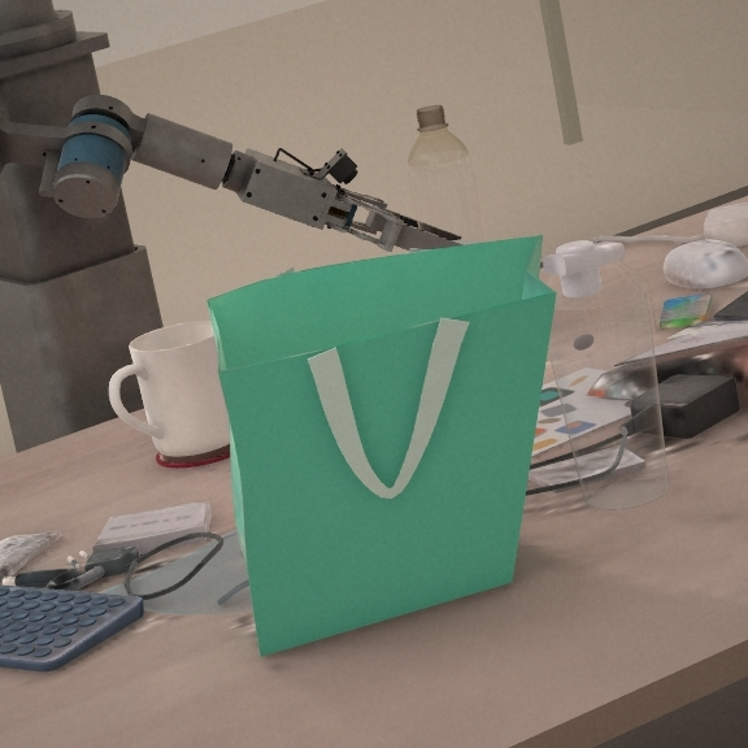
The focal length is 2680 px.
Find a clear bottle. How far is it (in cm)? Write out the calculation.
Location: (440, 187)
Edges: (429, 106), (452, 241)
Apparent span = √((452 − 429)² + (241 − 106)²) = 137 px
True span ≈ 12.8 cm
Distance = focal length × true span / apparent span = 2680 × 12.8 / 137 = 250.4 cm
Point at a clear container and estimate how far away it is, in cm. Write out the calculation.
Location: (608, 448)
Edges: (594, 244), (615, 510)
Apparent span = √((615 − 594)² + (510 − 244)²) = 267 px
True span ≈ 20.8 cm
Distance = focal length × true span / apparent span = 2680 × 20.8 / 267 = 208.8 cm
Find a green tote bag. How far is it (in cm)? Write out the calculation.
Location: (342, 509)
Edges: (371, 258), (428, 607)
Apparent span = √((428 − 371)² + (607 − 258)²) = 354 px
True span ≈ 25.9 cm
Distance = focal length × true span / apparent span = 2680 × 25.9 / 354 = 196.1 cm
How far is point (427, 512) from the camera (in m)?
1.913
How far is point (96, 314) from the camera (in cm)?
268.6
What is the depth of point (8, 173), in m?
2.630
